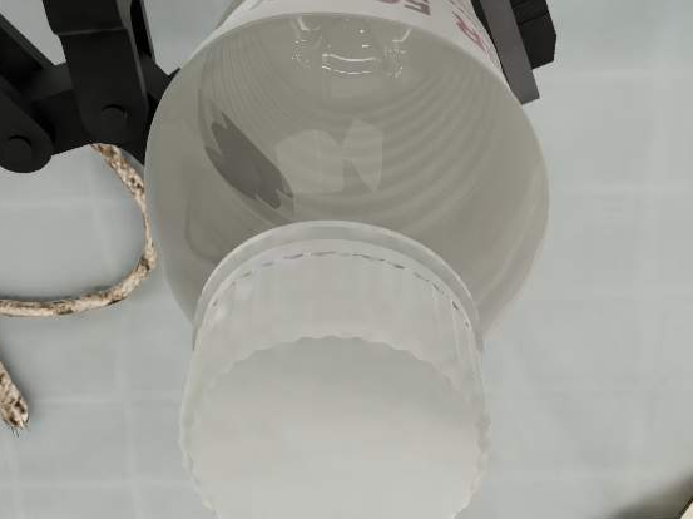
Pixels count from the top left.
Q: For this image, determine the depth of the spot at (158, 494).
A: roughly 374 mm
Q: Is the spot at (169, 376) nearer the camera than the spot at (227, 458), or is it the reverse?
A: the spot at (227, 458)
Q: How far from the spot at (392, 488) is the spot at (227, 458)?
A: roughly 16 mm
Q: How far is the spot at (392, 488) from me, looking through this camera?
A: roughly 91 mm
